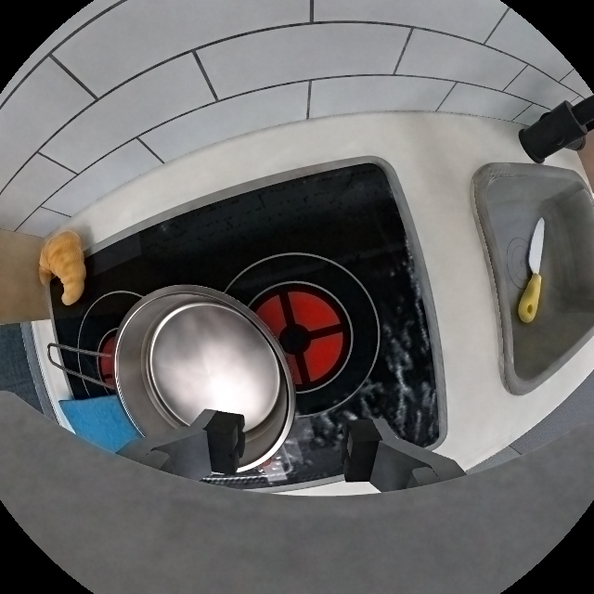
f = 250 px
horizontal and vertical fingertip correction for the silver metal pot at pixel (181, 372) ... Left by 7 cm, up by 1 cm.
in-hand camera vertical offset from the gripper's centerline to the toy knife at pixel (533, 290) ... Up by 6 cm.
fingertip aim correction toward the golden orange croissant ... Left by 15 cm, up by 7 cm.
end effector to the silver metal pot axial ... 4 cm.
the toy knife left/right of gripper ... Right.
